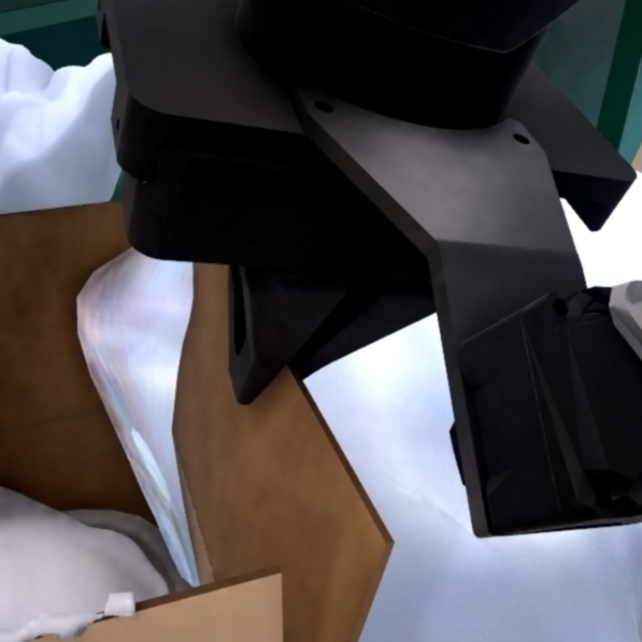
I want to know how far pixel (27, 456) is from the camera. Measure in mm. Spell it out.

Three hundred eight millimetres

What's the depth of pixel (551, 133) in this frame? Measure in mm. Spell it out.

One hundred fifty-five millimetres

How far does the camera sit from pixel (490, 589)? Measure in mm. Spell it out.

Two hundred seventy-one millimetres

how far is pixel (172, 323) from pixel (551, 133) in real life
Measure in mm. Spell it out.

One hundred sixty-six millimetres

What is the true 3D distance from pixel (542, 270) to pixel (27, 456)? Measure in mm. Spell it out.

Two hundred fifty-eight millimetres

